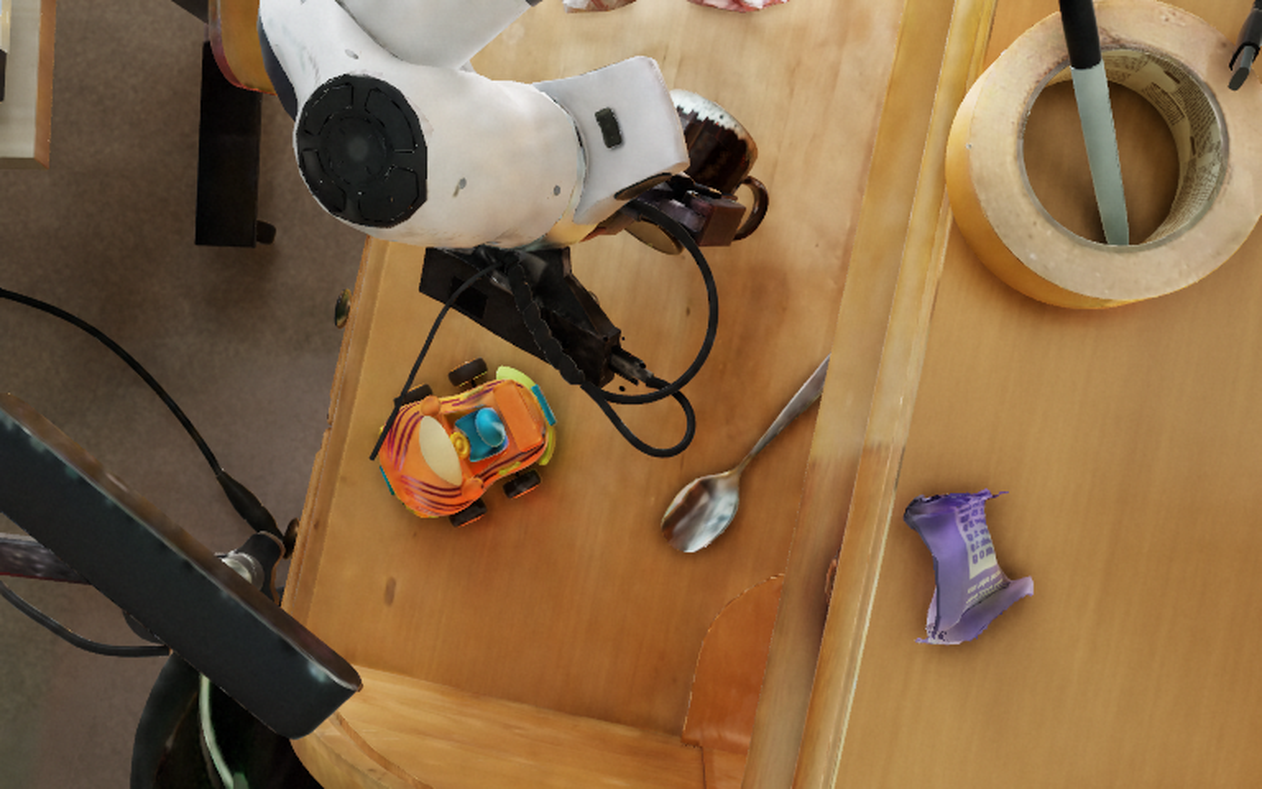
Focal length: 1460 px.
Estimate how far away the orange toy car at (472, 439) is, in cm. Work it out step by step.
Real size ≈ 12.2 cm
Edges: (386, 483), (547, 402)
Apparent size = √((547 − 386)² + (483 − 402)²) = 180 px
Depth = focal length × real size ÷ apparent size = 1460 × 12.2 ÷ 180 = 99.0 cm
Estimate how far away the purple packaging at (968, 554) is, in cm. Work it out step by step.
Real size ≈ 5.9 cm
Edges: (963, 493), (976, 639)
Apparent size = √((976 − 963)² + (639 − 493)²) = 147 px
Depth = focal length × real size ÷ apparent size = 1460 × 5.9 ÷ 147 = 58.6 cm
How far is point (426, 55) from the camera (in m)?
0.711
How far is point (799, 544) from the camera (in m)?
0.662
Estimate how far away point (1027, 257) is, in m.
0.561
